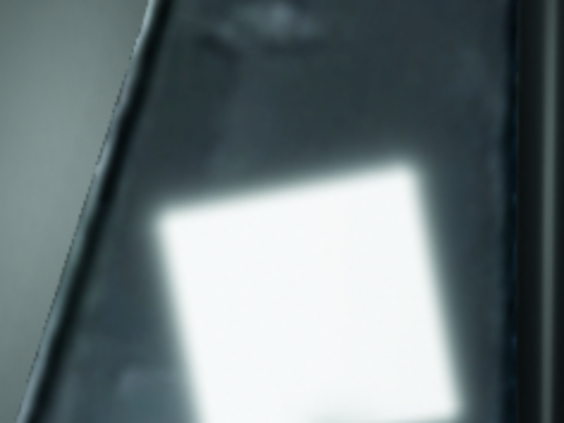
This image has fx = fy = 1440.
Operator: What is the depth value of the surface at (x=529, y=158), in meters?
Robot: Looks like 0.113 meters.
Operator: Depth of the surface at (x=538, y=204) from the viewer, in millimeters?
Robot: I'd estimate 113 millimeters.
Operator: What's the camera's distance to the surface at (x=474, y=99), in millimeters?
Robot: The surface at (x=474, y=99) sits about 117 millimeters away.
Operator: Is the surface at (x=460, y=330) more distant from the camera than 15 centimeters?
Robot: No
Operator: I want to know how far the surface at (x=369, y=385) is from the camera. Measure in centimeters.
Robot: Close to 11.9 centimeters.
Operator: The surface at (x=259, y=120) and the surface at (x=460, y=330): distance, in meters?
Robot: approx 0.024 meters
